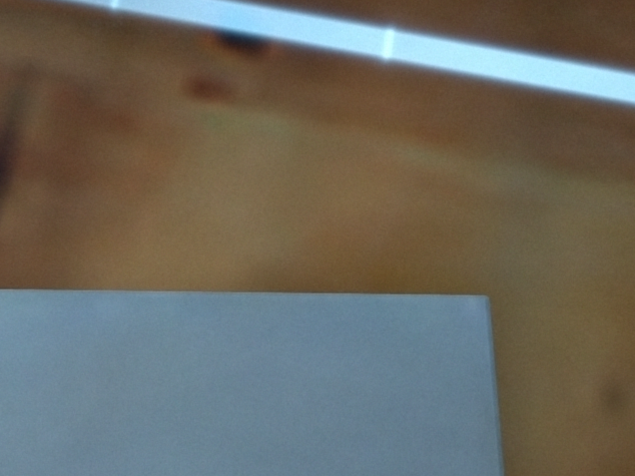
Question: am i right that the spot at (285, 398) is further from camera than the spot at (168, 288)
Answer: no

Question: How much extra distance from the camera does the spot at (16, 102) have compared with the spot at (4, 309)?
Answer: Close to 75 millimeters.

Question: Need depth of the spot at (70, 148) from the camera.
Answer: I'd say 177 millimeters.

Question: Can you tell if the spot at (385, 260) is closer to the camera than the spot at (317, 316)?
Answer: no

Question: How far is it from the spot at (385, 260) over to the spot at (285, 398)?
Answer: Close to 75 millimeters.

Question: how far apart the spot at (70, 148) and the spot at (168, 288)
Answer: About 32 millimeters, straight-line.

